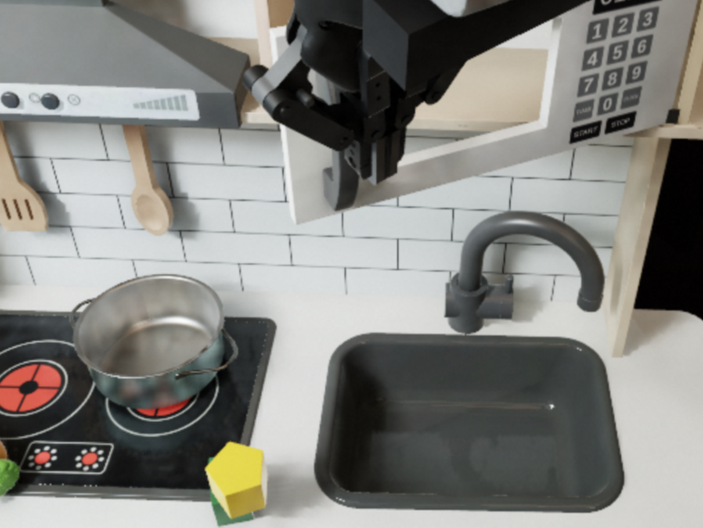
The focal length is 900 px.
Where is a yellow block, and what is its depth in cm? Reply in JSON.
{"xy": [242, 488], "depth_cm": 60.5}
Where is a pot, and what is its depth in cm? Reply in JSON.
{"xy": [159, 355], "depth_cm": 78.7}
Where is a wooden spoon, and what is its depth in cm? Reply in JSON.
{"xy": [157, 205], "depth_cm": 76.5}
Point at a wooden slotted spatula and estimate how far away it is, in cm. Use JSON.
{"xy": [14, 207], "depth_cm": 76.9}
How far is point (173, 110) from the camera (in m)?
0.607
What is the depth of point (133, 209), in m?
0.774
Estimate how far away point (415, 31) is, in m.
0.283
